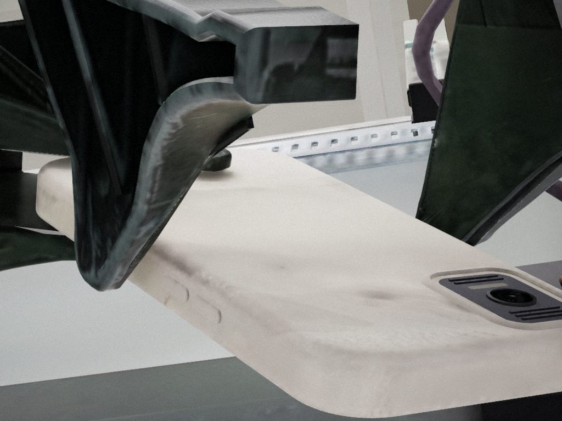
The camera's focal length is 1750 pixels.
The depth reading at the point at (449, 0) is sixty-two centimetres.
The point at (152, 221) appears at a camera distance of thirty-six centimetres.
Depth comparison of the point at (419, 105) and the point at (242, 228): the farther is the point at (419, 105).
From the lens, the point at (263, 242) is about thirty-nine centimetres away.
